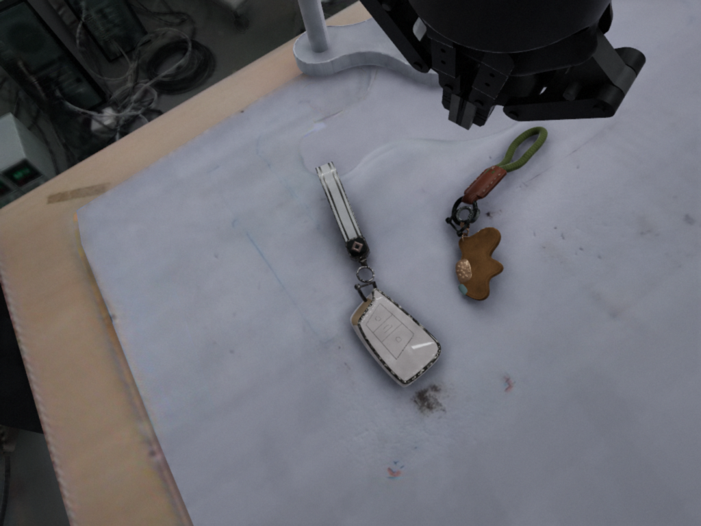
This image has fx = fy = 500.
Operator: The white car key fob near (391, 321) and the green cord keychain near (479, 244): distance?
[A] 176 mm
[B] 704 mm
[C] 88 mm
[D] 352 mm
Robot: [C] 88 mm
Operator: Estimate the true distance between point (507, 224) and point (541, 177).
[A] 9 mm
[B] 29 mm
[C] 54 mm
[D] 16 mm
Robot: [C] 54 mm
Operator: how far between point (346, 294) and point (317, 371)
[A] 38 mm
[B] 64 mm
Robot: [B] 64 mm
Operator: Estimate depth: point (346, 294).
[A] 197 mm
[B] 544 mm
[C] 276 mm
[D] 387 mm
Robot: [D] 387 mm
Operator: Distance from point (453, 354) to point (468, 149)?
[A] 185 mm
[B] 342 mm
Robot: [A] 185 mm
Operator: What's the camera's distance to point (468, 149)?
[A] 666 mm
[B] 432 mm
Robot: [B] 432 mm
